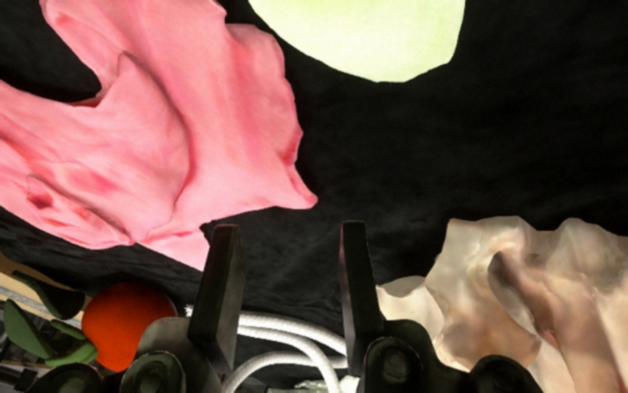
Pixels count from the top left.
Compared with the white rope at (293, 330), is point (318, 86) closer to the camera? yep
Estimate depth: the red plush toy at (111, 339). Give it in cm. 31.2 cm
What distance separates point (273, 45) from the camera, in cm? 13.0 cm
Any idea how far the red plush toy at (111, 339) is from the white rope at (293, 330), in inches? 5.7 in
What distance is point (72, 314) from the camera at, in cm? 34.7 cm
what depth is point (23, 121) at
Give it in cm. 18.2 cm
